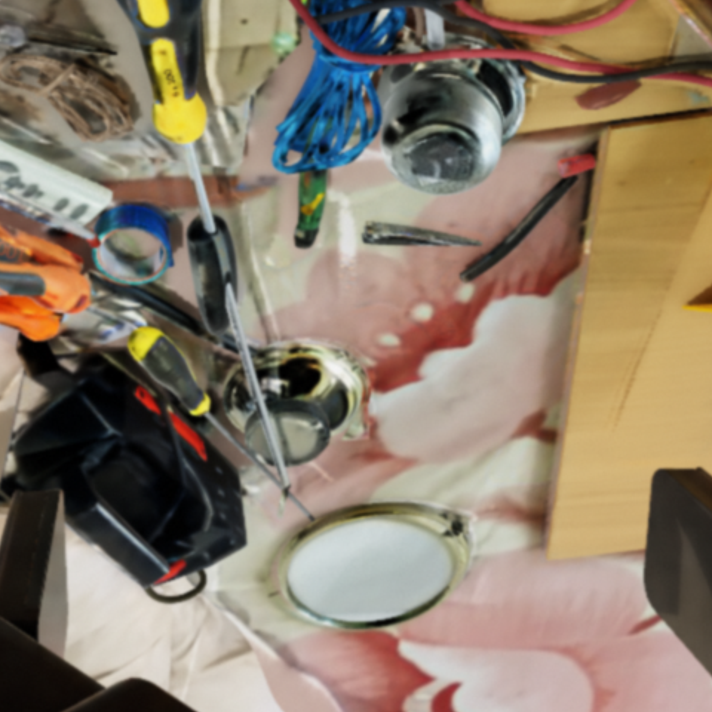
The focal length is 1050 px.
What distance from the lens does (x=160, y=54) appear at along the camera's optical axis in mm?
504

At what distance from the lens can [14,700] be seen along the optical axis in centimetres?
9.5

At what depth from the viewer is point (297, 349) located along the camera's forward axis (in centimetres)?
71.1

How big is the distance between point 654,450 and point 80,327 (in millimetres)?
452

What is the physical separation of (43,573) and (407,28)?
474 millimetres

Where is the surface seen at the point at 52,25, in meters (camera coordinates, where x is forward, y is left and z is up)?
(0.510, 0.154, 0.168)

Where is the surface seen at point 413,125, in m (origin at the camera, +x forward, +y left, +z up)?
(0.542, -0.029, 0.119)

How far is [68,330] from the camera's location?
2.168ft

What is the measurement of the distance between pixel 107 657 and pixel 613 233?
490 mm

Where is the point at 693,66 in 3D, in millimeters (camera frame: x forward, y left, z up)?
(580, -178, 156)

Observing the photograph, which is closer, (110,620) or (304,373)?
(304,373)

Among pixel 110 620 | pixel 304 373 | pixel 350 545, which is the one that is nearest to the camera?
pixel 304 373

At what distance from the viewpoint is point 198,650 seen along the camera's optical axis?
0.933m

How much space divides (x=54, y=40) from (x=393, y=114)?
0.179 m

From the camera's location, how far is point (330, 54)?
533 millimetres

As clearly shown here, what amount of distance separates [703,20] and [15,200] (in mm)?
374

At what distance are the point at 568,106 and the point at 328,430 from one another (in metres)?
0.274

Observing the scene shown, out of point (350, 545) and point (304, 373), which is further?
point (350, 545)

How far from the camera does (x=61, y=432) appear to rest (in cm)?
65.1

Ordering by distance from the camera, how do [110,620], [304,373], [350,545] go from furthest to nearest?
[350,545]
[110,620]
[304,373]

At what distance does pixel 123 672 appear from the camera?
0.841 metres

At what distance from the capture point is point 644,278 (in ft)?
2.334
